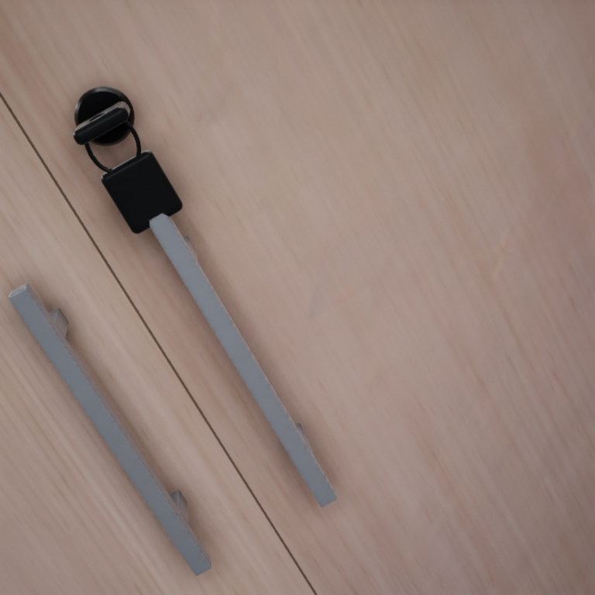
Input: What's the distance to the spot at (319, 336) from the camera position? Answer in millimetres.
Output: 455 millimetres.
Input: Estimate the distance that separates the spot at (448, 198) and the spot at (319, 336). Answer in millimetres.
Output: 79 millimetres.
Input: How far is the spot at (221, 258) from me, looking through this camera? Answer in millimetres.
Output: 440 millimetres.
Input: 970 millimetres: is the spot at (156, 97) farther than that from the camera? Yes or no?
Output: No.
Input: Find the distance between the spot at (369, 346) and the camera. Answer in millimetres.
Output: 459 millimetres.
Input: Determine whether the spot at (144, 233) is positioned at a distance of less than 300 millimetres from the camera. Yes or no?
Output: No.
